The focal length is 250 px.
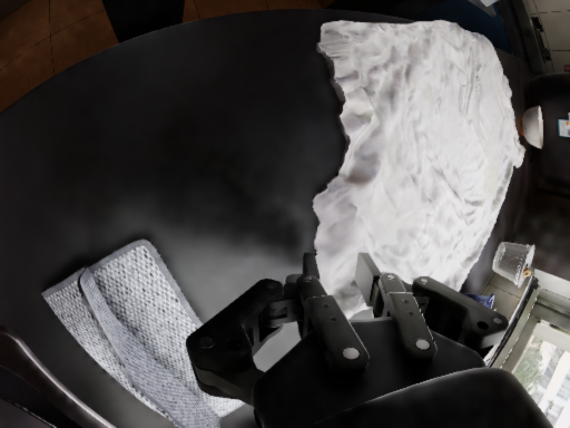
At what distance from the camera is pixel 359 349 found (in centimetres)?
6.6

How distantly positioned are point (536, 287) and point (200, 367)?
750mm

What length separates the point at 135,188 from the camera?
0.389 ft

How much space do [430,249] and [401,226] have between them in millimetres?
66

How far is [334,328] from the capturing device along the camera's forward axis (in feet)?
0.25

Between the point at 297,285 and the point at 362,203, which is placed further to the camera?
the point at 362,203

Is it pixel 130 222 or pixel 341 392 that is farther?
pixel 130 222

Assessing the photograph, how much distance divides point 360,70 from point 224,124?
0.11 meters

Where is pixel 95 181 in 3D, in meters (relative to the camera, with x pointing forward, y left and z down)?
(0.107, 0.105, -0.018)

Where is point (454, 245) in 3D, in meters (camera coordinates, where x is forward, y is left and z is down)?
(0.277, -0.230, 0.043)

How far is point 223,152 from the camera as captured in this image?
13.6 centimetres

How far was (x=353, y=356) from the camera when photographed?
62mm

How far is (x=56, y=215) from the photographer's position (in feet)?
0.32

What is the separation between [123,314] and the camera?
12.5cm

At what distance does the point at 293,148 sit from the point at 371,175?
0.06m

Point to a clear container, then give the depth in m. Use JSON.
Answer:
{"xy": [512, 264], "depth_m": 0.349}

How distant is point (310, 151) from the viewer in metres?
0.16

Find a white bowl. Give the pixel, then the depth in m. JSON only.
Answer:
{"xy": [531, 128], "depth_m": 0.345}

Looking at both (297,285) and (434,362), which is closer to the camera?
(434,362)
